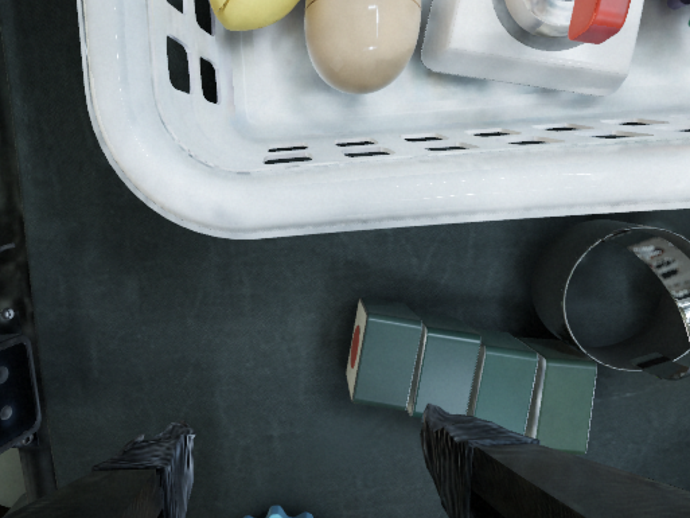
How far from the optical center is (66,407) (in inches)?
11.10

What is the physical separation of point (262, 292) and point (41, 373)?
111 millimetres

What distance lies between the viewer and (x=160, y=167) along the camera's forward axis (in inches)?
6.31

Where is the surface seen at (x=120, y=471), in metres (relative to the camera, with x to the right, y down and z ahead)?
(-0.040, 0.038, 0.108)

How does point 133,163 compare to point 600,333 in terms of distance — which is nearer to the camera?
point 133,163

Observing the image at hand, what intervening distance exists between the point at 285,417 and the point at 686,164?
0.190 m

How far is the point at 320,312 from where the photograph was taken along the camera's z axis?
286mm

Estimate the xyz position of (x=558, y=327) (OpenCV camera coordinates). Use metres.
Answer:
(0.084, 0.028, 0.272)

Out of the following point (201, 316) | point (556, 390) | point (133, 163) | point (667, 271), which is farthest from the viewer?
point (201, 316)

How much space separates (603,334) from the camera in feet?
0.979

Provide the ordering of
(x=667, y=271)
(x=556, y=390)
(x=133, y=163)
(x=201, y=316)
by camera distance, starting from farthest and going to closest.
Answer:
(x=201, y=316) > (x=556, y=390) > (x=667, y=271) > (x=133, y=163)

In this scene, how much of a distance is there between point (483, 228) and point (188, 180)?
16.0cm

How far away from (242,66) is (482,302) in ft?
0.476

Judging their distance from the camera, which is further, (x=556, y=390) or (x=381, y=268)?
(x=381, y=268)

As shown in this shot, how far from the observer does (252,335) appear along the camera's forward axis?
28.5cm

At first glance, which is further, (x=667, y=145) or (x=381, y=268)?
(x=381, y=268)

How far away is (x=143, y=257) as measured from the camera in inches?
10.86

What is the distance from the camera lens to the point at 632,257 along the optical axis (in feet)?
0.967

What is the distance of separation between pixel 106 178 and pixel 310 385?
130mm

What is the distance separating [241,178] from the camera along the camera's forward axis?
6.69 inches

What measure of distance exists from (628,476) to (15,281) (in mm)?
259

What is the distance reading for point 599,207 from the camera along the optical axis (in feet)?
0.598

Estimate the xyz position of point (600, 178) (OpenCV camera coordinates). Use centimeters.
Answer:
(6.2, -2.0, 17.0)
